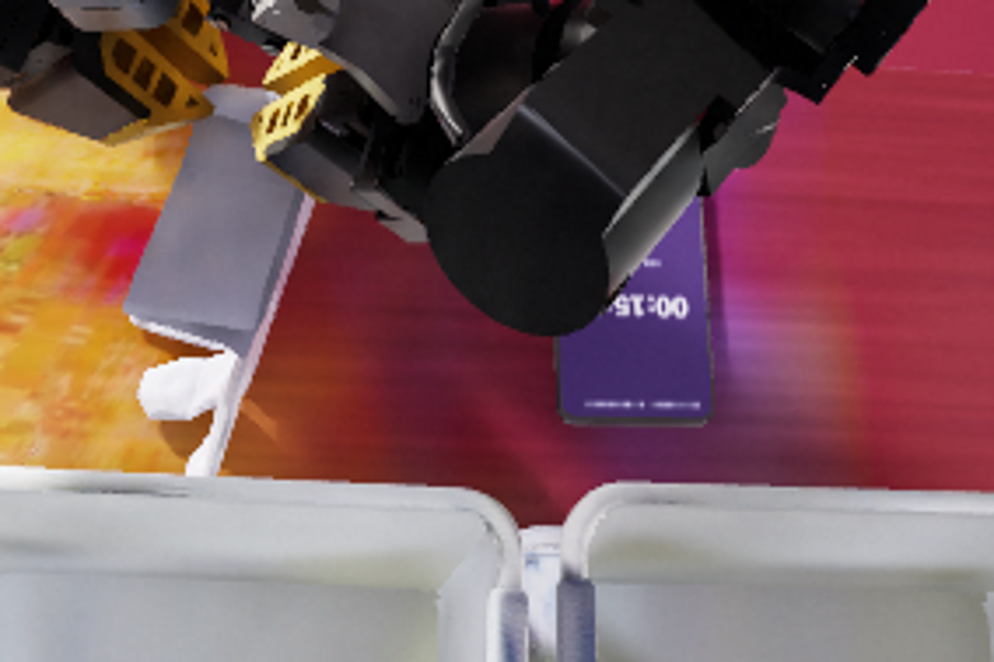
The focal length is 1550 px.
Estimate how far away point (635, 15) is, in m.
0.420
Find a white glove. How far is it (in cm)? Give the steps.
Pixel: (204, 218)
Endpoints: (143, 252), (276, 301)
Size in the image = sqrt((276 - 143)^2 + (301 - 252)^2) = 142 px
Real size ≈ 5.1 cm
Depth = focal length * real size / size in the image = 1550 * 5.1 / 142 = 55.7 cm
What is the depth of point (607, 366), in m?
0.715
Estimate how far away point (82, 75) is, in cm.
52.4
